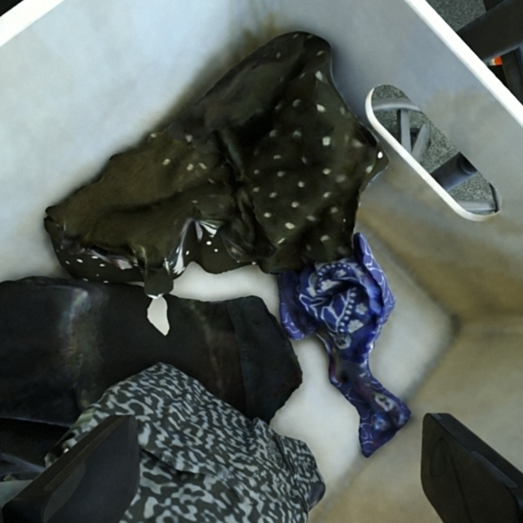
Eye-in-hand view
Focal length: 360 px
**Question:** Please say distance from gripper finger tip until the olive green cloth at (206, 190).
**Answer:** ~0.187 m

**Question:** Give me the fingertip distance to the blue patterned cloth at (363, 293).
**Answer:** ~0.161 m

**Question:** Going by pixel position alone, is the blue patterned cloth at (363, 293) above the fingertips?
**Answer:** yes

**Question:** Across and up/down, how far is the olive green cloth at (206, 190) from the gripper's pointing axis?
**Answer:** 0.050 m to the left, 0.101 m up

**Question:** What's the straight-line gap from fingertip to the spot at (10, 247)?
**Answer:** ~0.189 m

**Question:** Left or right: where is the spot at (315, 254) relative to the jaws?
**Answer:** right

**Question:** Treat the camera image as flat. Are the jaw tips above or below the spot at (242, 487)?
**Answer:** above

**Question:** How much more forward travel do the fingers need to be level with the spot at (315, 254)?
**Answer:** ~0.144 m

